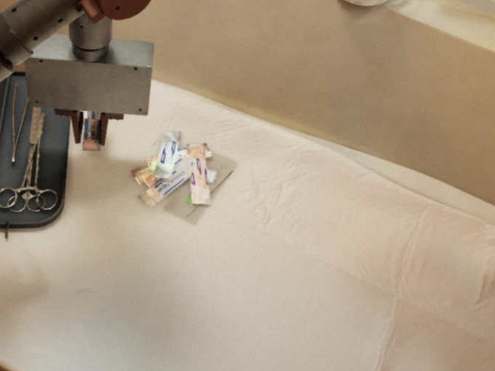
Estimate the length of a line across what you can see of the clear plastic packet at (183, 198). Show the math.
Physical size ≈ 4.9 cm
Edges: (174, 191), (202, 213)
Size in the image = √((202 − 174)² + (213 − 191)²) = 36 px
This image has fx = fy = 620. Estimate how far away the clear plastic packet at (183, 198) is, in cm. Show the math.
Depth = focal length × physical size / size in the image = 620 × 4.9 / 36 = 84.4 cm
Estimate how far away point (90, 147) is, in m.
0.83
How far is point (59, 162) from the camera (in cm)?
84.0
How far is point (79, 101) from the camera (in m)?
0.75
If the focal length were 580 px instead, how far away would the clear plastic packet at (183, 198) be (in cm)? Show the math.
Depth = focal length × physical size / size in the image = 580 × 4.9 / 36 = 78.9 cm
